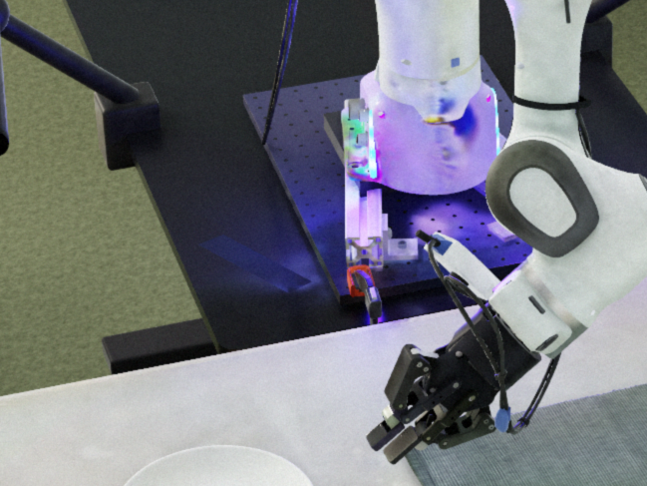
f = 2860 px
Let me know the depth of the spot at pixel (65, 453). 288 centimetres.
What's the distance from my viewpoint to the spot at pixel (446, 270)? 314 centimetres.
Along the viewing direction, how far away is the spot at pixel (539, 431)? 287 centimetres.
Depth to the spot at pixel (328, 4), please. 369 centimetres.
